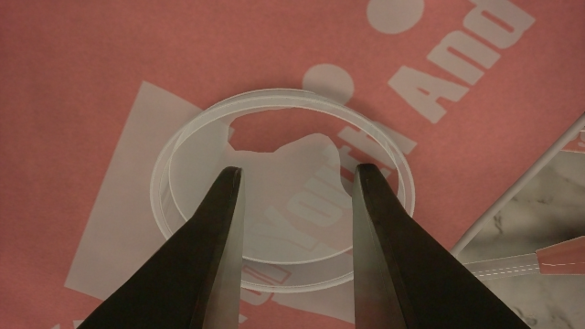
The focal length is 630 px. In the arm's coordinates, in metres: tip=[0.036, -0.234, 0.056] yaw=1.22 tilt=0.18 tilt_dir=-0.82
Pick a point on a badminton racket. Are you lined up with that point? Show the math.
Badminton racket: at (554, 261)
Where the gripper would land: (294, 207)
Gap right in the image ≈ 0.089 m
Gap up in the image ≈ -0.045 m
Image right, in the arm's axes = (cos(yaw), sin(yaw)) = (cos(1.22), sin(1.22)) = (0.344, 0.939)
Image up, in the arm's axes = (-sin(yaw), cos(yaw)) = (-0.939, 0.344)
Move = gap right · image right + gap up · image up = 0.089 · (0.344, 0.939) + (-0.045) · (-0.939, 0.344) = (0.073, 0.068) m
New position = tip + move = (0.036, -0.234) + (0.073, 0.068) = (0.109, -0.166) m
Length of the move = √(0.073² + 0.068²) = 0.100 m
Lined up (within 0.02 m)? 0.100 ≥ 0.02, so no
